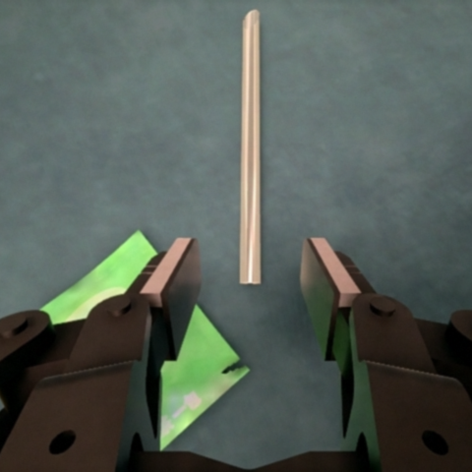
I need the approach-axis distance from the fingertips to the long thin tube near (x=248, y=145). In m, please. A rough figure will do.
0.08 metres

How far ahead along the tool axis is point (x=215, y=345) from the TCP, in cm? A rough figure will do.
2 centimetres

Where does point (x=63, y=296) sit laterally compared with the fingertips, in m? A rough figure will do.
Left by 0.10 metres

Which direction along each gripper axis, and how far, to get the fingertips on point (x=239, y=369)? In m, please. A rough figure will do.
Left by 0.01 metres, down by 0.07 metres, forward by 0.02 metres

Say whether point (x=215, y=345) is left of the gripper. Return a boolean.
True

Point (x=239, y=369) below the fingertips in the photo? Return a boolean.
True

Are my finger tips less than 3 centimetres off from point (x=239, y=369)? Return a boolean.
False

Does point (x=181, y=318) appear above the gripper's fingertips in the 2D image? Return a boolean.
False

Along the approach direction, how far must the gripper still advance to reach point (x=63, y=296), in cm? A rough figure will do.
4 centimetres

